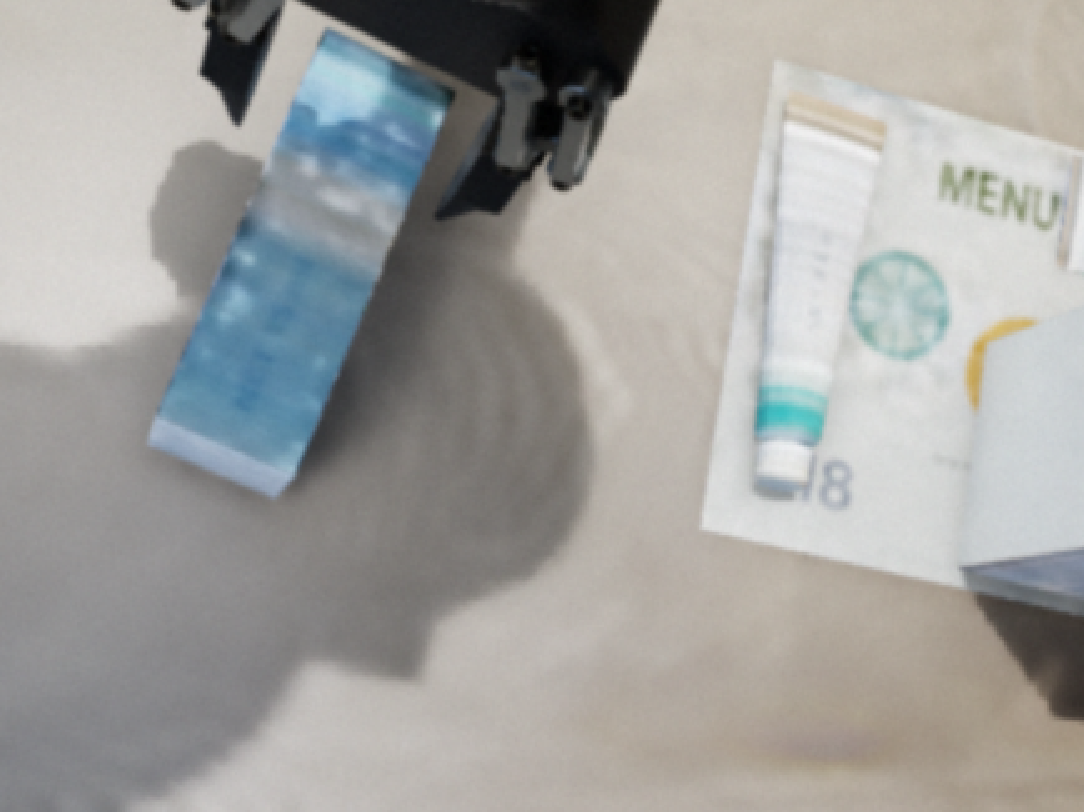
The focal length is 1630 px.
- How much distance separates the camera from the white tube at x=830, y=243 in cm? Reply in plain English.
- It's about 50.5 centimeters away.
- I'd like to know the width of the white tube at x=830, y=243. I need it in cm. Reply in plain English.
- Close to 2.7 centimeters.
